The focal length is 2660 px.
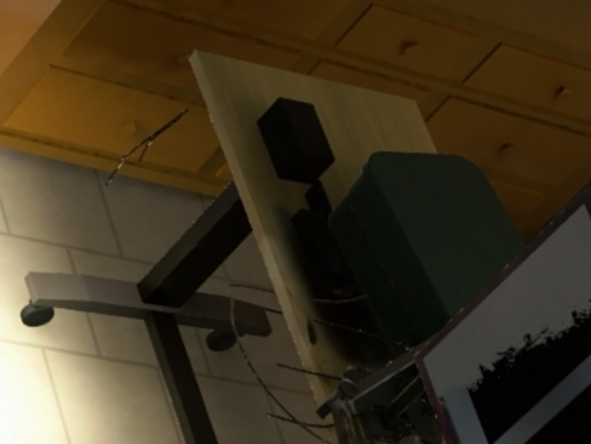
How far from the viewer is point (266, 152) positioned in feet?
17.501

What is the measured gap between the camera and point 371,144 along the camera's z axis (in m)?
5.581

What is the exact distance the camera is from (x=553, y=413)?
3831 mm

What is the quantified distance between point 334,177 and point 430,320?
522 millimetres

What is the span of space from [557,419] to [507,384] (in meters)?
0.122

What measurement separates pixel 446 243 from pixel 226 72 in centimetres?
63.3

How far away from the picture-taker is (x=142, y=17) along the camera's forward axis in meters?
5.848

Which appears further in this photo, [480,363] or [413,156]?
[413,156]

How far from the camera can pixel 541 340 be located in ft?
12.669

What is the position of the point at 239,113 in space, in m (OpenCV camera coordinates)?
(-0.113, -0.218, 5.362)

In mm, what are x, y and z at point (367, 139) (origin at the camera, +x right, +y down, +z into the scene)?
(151, -173, 5585)

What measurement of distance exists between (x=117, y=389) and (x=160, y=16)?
2.704 ft

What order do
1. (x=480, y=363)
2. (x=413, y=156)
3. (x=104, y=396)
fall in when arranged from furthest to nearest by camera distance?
1. (x=104, y=396)
2. (x=413, y=156)
3. (x=480, y=363)

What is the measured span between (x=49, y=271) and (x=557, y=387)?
7.659 ft

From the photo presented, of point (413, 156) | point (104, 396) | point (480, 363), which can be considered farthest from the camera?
point (104, 396)

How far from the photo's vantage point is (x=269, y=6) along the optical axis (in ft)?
19.467

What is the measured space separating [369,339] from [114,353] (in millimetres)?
957

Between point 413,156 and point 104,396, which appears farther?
point 104,396

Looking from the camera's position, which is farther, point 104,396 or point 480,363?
point 104,396

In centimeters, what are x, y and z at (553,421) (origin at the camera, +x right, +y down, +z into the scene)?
(37.1, 28.8, 382.6)

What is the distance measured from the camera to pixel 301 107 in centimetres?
535.2

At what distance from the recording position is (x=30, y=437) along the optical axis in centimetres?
559.8

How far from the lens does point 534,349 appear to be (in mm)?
3883
